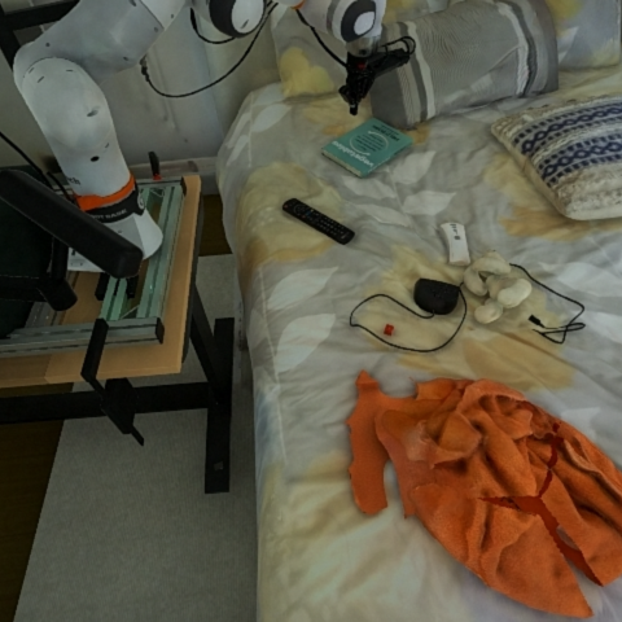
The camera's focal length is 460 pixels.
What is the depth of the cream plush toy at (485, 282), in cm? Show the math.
Actual size ≈ 12.5 cm
Edges: (470, 265), (509, 308)
Size in the image = √((509 − 470)² + (308 − 265)²) = 58 px
Depth = focal length × actual size / size in the image = 460 × 12.5 / 58 = 99.1 cm
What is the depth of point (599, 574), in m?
0.609
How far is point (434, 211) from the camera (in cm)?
120.9
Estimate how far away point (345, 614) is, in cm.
63.5
